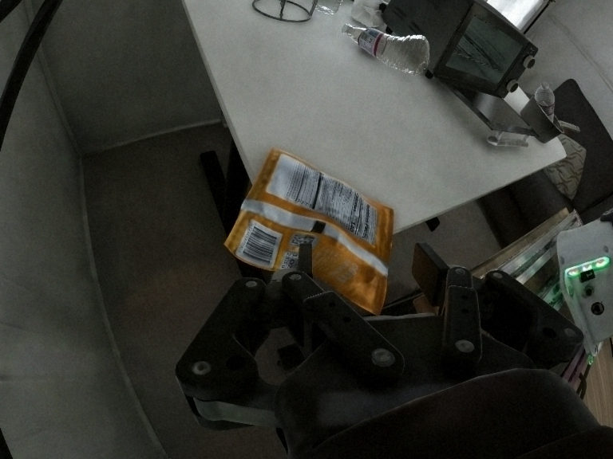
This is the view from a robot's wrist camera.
- how far between the toaster oven @ (498, 49) and the orange snack bag @ (295, 196)
In centimeters, please.
- 74.6 centimeters.
- How much distance separates the camera from the clear water bottle @ (548, 100) (centimeters)?
- 55.9 centimeters.
- How far apart are the spot at (539, 118) and the metal stand @ (311, 11) in real space, point to point (centimeters)?
- 68.6 centimeters.
- How much is the distance from the spot at (151, 301) to the clear water bottle @ (548, 100) (centimeters)?
- 137.1 centimeters.
- Measure the straight-line distance from the spot at (439, 170) to the silver saucepan @ (531, 108). In centimeters, please.
- 58.8 centimeters.
- Please give distance of the spot at (108, 203) from the spot at (250, 87). In centimeters, please.
- 90.3 centimeters.
- What's the depth of the spot at (539, 118) in this frame (centimeters)?
- 60.6 centimeters.
- At what distance from the camera does the orange snack bag @ (295, 196) appear (centimeters)?
- 25.4 centimeters.
